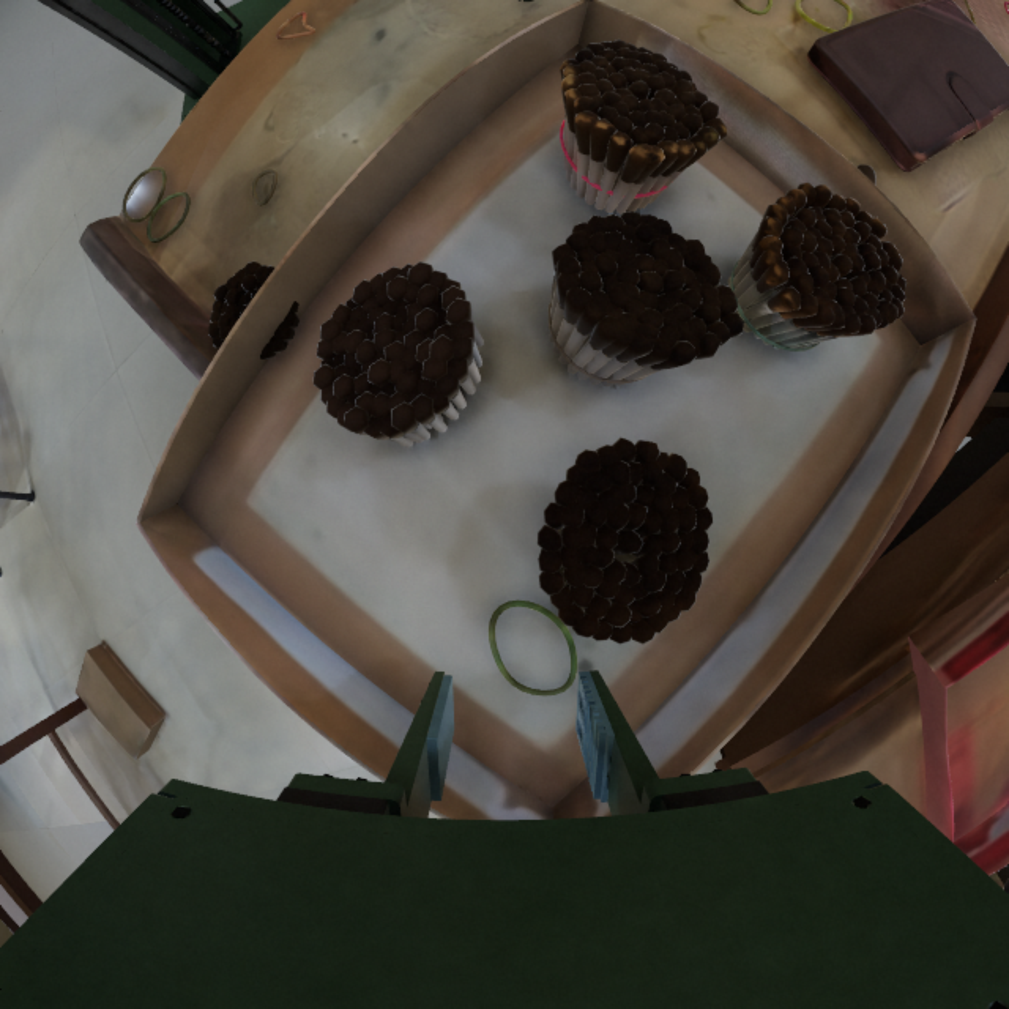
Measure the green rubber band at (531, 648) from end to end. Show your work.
Physical span: about 3.6 cm
Opposite edges: (490, 648), (575, 648)
Span in pixels = 575 - 490 = 85 px
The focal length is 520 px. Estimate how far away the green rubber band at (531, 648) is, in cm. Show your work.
Distance = focal length * physical span / span in pixels = 520 * 3.6 / 85 = 22.0 cm
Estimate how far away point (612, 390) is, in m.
0.208
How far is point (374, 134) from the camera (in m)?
0.223
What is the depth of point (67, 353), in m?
1.103
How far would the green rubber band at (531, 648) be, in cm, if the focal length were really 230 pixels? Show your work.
Distance = focal length * physical span / span in pixels = 230 * 3.6 / 85 = 9.7 cm
